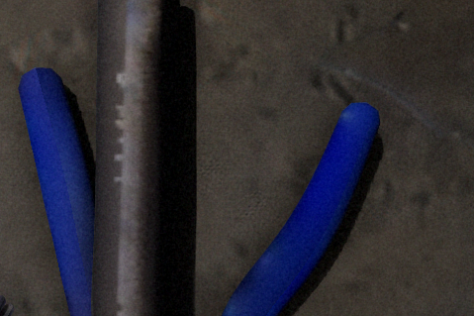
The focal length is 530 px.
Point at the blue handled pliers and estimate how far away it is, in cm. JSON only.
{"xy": [351, 146], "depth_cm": 12.1}
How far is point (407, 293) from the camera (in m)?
0.14
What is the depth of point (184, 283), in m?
0.14
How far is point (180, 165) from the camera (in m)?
0.13
